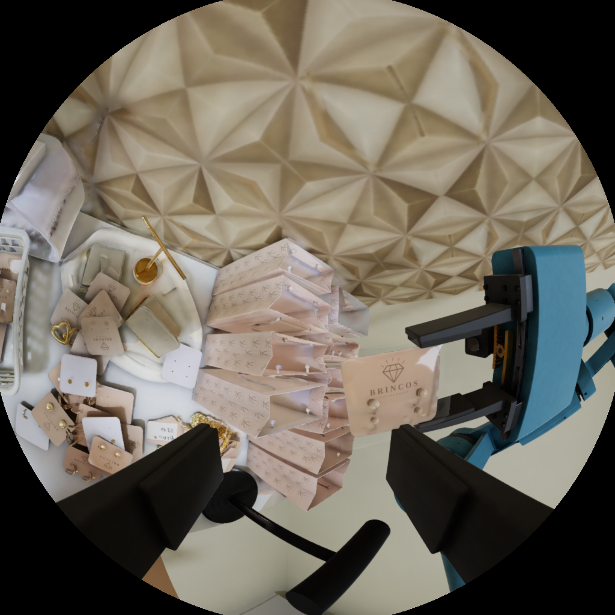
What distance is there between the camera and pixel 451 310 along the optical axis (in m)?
0.488

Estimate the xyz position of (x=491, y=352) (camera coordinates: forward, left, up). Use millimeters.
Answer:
(134, -151, -37)

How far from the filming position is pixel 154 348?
0.214 metres

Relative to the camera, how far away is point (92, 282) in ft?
0.514

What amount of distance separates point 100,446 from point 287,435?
253mm

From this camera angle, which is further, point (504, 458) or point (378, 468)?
point (378, 468)

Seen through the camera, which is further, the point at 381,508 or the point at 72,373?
the point at 381,508

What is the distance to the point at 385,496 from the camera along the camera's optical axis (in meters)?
0.920

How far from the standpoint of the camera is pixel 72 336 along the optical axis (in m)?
0.144

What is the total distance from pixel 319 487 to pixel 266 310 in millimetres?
292

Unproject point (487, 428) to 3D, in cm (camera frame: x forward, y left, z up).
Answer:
(19.5, -24.4, -16.4)

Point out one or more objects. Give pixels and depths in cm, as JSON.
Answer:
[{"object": "white card", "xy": [92, 427], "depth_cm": 12.6}, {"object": "black stand", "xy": [226, 504], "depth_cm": 23.9}, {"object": "earring card", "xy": [381, 382], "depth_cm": 10.3}, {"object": "pink paper gift bag", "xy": [290, 402], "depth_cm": 28.8}]

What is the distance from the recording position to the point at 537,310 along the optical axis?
0.259 ft

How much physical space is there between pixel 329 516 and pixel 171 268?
176.4cm

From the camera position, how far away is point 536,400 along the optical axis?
8.2 cm

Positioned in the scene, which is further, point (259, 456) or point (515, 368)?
point (259, 456)

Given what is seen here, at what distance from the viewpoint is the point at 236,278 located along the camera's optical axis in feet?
0.953

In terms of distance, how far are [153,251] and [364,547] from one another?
0.453 metres
